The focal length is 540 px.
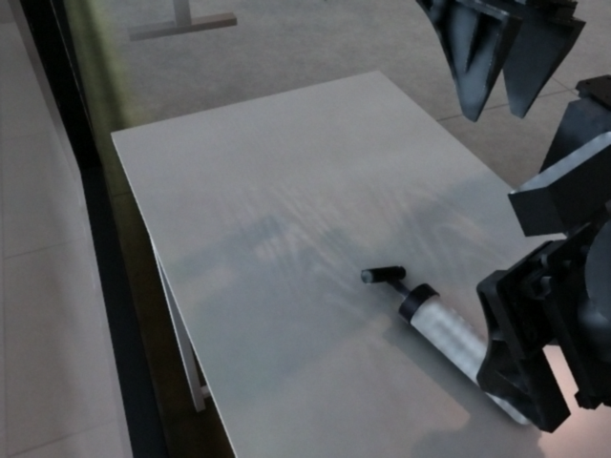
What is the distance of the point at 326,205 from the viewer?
1.970ft

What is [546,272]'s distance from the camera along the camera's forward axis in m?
0.307

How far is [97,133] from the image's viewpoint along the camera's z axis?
1.927 meters

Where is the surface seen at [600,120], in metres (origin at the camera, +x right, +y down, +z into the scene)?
(0.404, -0.148, 0.736)

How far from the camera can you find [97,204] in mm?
1457

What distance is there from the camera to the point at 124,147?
26.26 inches

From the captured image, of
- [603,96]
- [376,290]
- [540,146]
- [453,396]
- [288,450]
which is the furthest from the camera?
[540,146]

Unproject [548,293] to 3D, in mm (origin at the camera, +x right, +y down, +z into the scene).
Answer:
(135, 36, 299)

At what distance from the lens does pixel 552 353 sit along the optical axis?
472 mm

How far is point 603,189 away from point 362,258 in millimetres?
288

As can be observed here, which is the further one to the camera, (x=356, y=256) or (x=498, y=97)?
(x=498, y=97)

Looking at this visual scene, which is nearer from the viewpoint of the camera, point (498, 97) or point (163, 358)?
point (163, 358)

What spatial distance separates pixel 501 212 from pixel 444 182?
74 mm

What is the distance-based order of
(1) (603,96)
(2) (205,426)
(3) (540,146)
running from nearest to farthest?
(1) (603,96), (2) (205,426), (3) (540,146)

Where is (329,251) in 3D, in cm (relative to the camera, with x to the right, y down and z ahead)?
(2.5, 2.3, 55.2)

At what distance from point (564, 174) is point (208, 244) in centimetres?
36.9

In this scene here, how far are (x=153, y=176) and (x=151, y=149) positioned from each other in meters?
0.054

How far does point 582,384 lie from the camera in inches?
12.25

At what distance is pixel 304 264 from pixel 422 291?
4.97 inches

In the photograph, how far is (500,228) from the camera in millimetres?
581

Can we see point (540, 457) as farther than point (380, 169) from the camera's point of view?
No

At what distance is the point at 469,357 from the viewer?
0.434 meters

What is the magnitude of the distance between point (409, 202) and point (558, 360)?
0.225 metres
